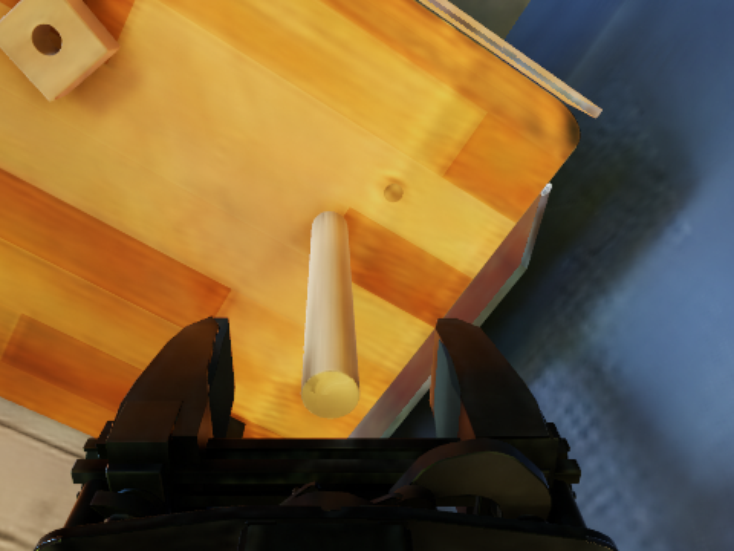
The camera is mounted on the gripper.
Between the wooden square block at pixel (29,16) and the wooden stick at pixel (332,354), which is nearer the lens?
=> The wooden stick
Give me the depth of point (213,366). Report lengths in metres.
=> 0.141m
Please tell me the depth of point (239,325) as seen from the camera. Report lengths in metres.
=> 0.283m
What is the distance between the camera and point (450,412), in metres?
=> 0.136m
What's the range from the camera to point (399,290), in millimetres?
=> 279mm
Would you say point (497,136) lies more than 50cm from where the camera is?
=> No
